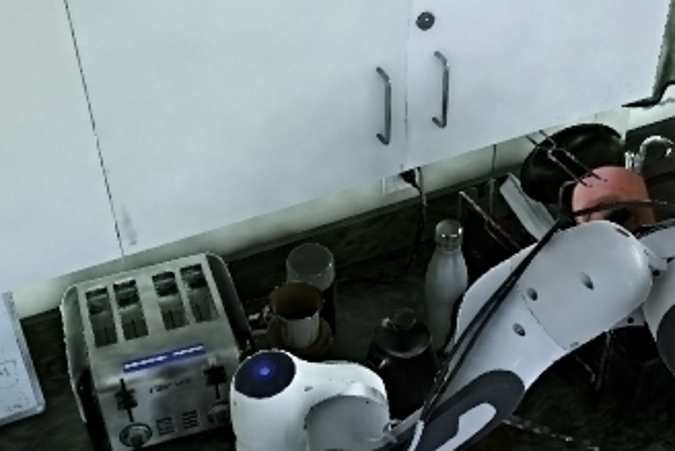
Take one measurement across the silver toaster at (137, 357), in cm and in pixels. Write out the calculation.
True size ≈ 28.7 cm
Endpoints: (70, 376), (251, 328)
Size in pixels = √((251 - 70)² + (376 - 328)²) = 187 px
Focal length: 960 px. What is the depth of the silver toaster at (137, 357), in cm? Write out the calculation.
Distance from the camera = focal length · true size / size in pixels = 960 · 28.7 / 187 = 147.3 cm
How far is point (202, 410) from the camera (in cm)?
152.2
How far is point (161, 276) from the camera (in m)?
1.614
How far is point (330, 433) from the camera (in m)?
1.022
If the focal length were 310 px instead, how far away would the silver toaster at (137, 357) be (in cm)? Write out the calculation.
Distance from the camera = focal length · true size / size in pixels = 310 · 28.7 / 187 = 47.6 cm
